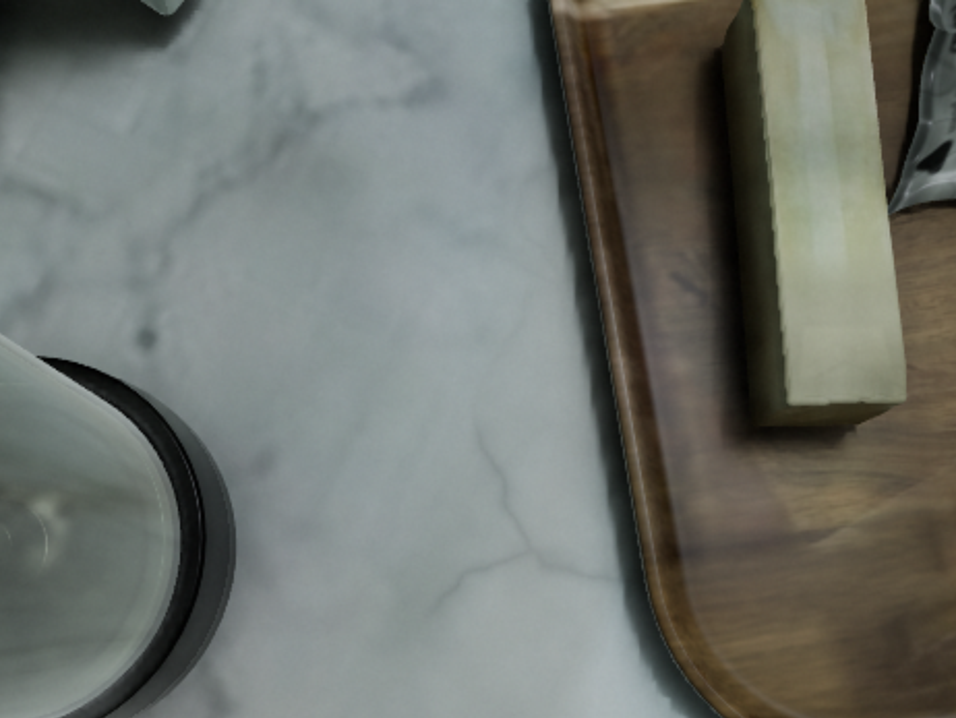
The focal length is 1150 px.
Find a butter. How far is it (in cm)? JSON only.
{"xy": [837, 257], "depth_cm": 29.5}
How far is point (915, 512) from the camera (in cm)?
31.7
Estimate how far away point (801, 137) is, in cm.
30.2
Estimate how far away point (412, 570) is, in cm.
32.8
